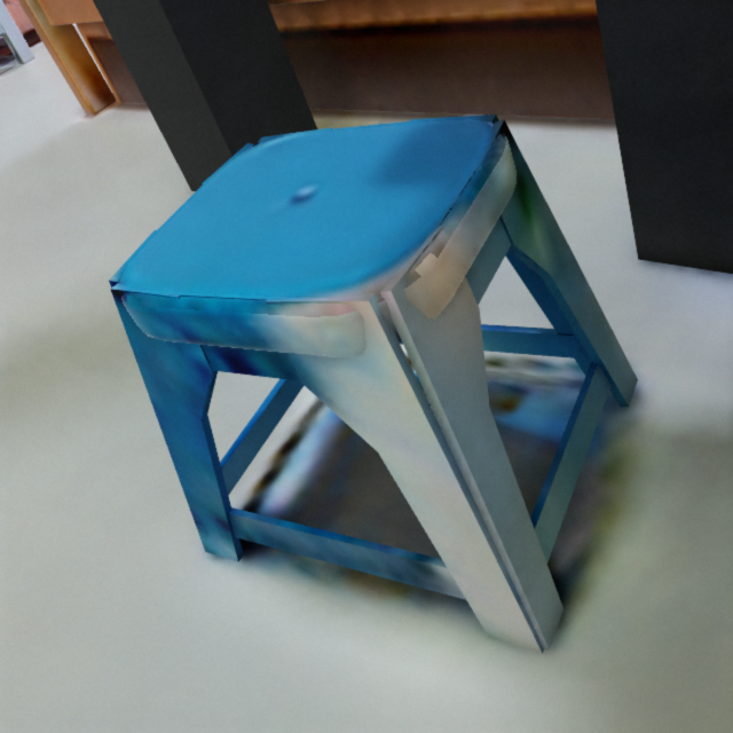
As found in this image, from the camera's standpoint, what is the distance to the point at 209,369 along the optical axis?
1.612 feet

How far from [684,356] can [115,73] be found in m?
1.31

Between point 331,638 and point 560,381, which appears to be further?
point 560,381

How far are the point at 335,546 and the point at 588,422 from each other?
18.5cm

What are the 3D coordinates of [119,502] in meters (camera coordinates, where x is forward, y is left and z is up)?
(0.719, 0.210, -0.115)

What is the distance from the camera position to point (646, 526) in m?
0.53

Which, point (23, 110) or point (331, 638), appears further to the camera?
point (23, 110)

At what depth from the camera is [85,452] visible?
0.79m

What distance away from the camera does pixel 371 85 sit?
1.16m

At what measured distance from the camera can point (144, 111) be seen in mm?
1560

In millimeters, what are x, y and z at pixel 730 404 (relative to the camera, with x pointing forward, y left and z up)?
(579, -249, -26)

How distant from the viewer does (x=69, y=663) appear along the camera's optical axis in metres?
0.60

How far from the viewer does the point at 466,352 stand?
43.9cm

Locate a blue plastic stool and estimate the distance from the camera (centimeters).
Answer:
(239, 266), 46.8 centimeters

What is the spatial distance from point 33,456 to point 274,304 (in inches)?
19.37

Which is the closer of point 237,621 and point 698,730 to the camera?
point 698,730

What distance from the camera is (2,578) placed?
69.4 centimetres

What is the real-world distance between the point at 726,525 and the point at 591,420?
0.343 ft
